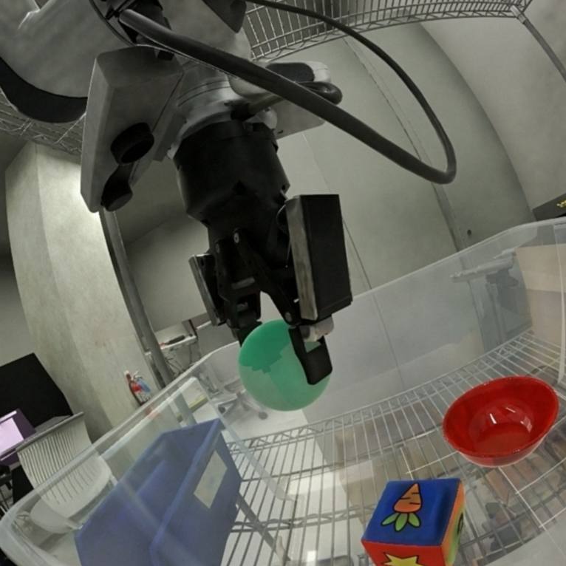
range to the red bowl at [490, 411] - 30.4 cm
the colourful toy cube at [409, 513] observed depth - 16.9 cm
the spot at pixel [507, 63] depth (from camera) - 59.1 cm
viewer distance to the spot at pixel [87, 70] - 11.2 cm
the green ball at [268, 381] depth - 15.9 cm
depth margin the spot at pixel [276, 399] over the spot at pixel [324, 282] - 2.5 cm
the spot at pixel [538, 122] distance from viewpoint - 62.2 cm
